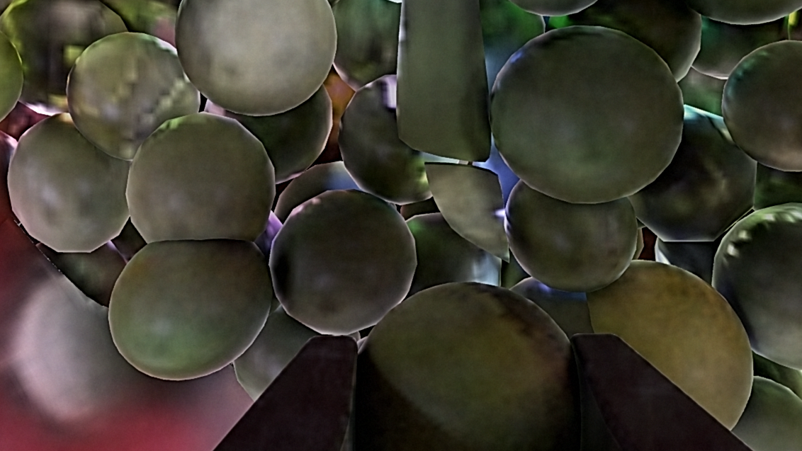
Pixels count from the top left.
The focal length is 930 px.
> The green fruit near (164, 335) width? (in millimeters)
20 mm
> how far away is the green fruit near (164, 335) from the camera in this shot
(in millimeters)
113 mm
